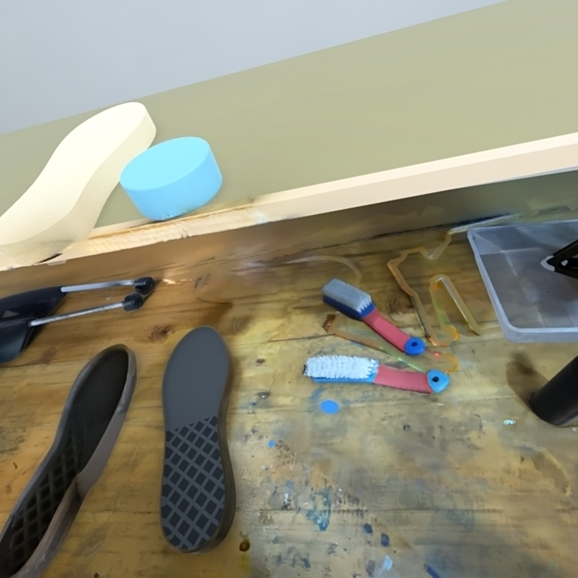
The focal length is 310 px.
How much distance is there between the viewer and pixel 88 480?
0.386 metres

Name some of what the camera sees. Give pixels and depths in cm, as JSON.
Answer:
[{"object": "shoe sole", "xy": [198, 410], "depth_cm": 40.8}, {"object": "cream sole", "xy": [41, 214], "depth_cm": 25.3}, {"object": "black shoe tree", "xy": [15, 332], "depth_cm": 57.0}, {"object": "light blue cylinder", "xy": [176, 188], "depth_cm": 23.1}]

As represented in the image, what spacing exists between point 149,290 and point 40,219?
352mm

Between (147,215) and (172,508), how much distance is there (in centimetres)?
30.8

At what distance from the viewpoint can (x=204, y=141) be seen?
0.843ft

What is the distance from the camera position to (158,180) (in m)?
0.230

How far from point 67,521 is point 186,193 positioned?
40.6 centimetres

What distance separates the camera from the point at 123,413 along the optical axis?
0.438m

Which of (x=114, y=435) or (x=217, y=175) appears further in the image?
(x=114, y=435)

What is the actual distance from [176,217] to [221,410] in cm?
25.9

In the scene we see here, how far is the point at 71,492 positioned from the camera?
0.371 meters

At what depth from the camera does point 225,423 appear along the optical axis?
1.323 ft

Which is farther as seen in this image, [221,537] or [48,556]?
[48,556]

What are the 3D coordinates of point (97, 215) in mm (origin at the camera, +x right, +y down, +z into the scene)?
(-169, -65, 276)

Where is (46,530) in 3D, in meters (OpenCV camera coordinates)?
(-0.268, 0.267, 0.346)

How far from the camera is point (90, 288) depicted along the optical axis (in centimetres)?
60.7

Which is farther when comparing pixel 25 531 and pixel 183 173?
pixel 25 531

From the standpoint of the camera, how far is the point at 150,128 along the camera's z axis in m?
0.360
